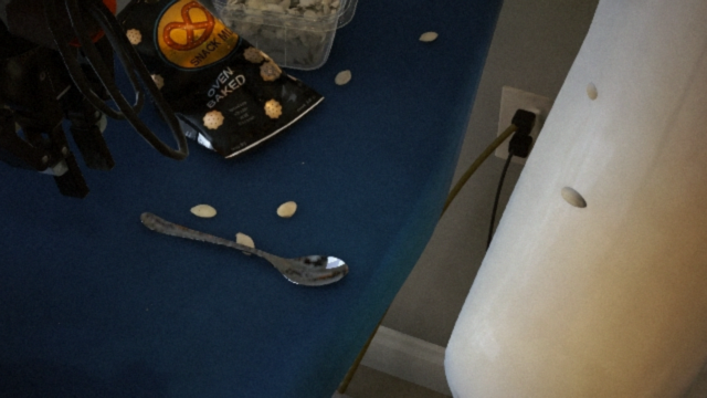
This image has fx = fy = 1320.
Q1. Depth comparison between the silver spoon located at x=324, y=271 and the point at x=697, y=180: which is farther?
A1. The silver spoon located at x=324, y=271.

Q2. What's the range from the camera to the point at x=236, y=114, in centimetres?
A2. 110.2 cm.

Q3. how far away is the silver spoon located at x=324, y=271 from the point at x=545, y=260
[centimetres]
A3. 47.0 cm.

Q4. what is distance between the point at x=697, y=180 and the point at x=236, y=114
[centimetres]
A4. 62.7 cm.

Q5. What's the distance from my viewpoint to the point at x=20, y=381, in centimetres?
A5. 93.0 cm.

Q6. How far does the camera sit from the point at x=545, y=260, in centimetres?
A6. 55.5 cm.

